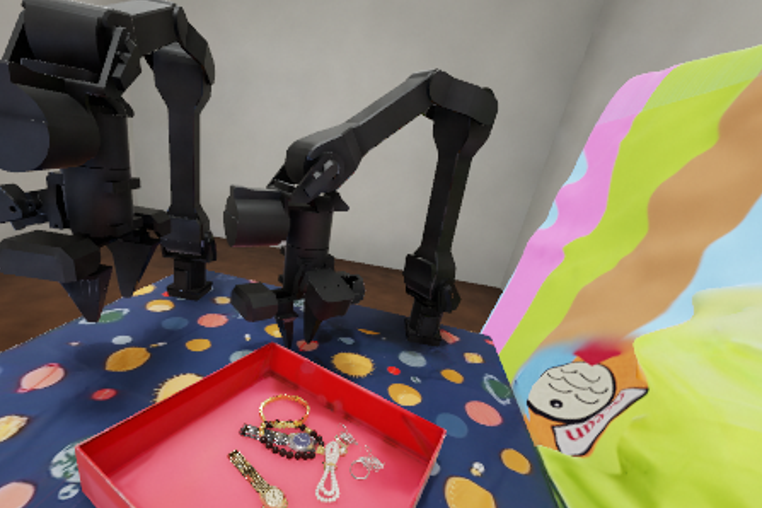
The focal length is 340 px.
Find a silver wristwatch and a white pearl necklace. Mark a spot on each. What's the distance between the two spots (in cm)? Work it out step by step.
Silver wristwatch: pixel (305, 445), depth ~ 35.7 cm
White pearl necklace: pixel (331, 469), depth ~ 33.8 cm
Offset in the image plane ~ 3.1 cm
Depth offset = 35.7 - 33.8 = 1.9 cm
Straight-line distance = sqrt(offset in the image plane**2 + depth offset**2) = sqrt(3.1**2 + 1.9**2) = 3.6 cm
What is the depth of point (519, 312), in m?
0.775
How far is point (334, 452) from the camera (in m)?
0.354
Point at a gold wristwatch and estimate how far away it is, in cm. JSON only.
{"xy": [271, 498], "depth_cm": 29.8}
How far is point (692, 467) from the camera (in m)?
0.324
